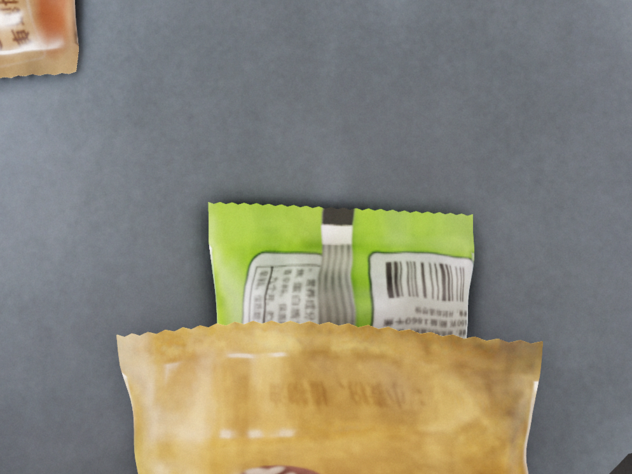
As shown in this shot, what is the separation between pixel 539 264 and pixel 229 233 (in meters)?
0.09

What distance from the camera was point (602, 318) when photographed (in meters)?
0.17

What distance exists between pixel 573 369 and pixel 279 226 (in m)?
0.10

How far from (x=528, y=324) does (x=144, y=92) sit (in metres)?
0.14

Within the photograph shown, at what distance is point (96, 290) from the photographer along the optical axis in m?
0.17

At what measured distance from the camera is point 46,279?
0.545 ft

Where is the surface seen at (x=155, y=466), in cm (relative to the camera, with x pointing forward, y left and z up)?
(11.1, 3.2, -4.6)

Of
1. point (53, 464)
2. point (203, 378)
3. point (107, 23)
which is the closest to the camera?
point (203, 378)

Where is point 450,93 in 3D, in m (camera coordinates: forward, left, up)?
(0.179, -0.042, 0.046)

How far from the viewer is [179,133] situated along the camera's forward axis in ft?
0.57

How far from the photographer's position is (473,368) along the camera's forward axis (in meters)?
0.11

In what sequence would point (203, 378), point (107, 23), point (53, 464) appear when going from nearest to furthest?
1. point (203, 378)
2. point (53, 464)
3. point (107, 23)

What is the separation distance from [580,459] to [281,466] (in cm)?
10.3

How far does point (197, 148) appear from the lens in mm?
174

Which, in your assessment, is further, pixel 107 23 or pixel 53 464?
pixel 107 23

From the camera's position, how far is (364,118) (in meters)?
0.18

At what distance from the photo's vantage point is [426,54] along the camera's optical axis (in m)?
0.18

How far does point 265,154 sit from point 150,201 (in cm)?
3.9

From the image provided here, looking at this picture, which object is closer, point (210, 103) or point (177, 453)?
point (177, 453)

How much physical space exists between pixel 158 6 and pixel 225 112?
0.04 meters

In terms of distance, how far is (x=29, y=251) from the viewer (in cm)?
16.7

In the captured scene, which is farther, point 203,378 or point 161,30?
point 161,30

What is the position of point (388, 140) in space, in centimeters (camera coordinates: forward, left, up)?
(17.6, -2.2, 3.0)
